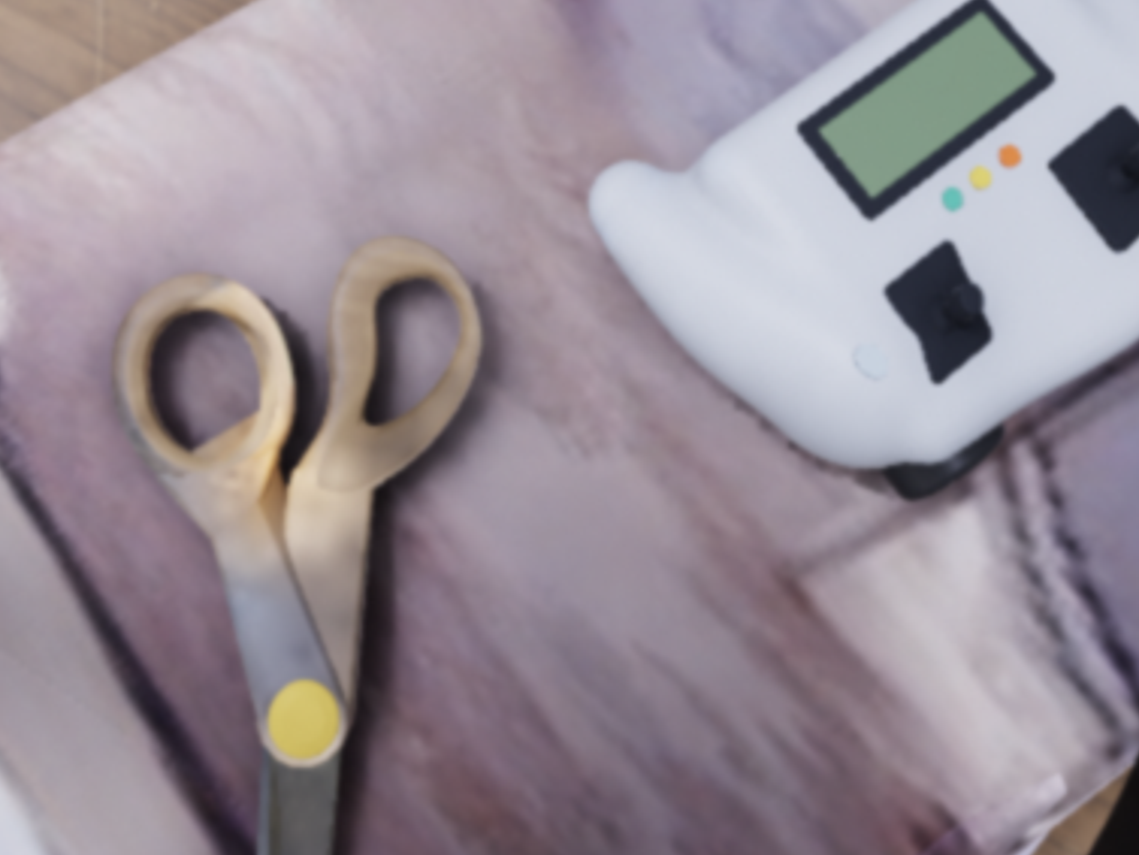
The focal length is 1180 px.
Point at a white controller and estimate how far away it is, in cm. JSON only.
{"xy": [1055, 200], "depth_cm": 26.8}
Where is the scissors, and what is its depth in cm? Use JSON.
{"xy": [267, 536], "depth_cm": 27.2}
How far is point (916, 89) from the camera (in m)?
0.27
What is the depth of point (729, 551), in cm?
30.1
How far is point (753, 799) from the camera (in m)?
0.29
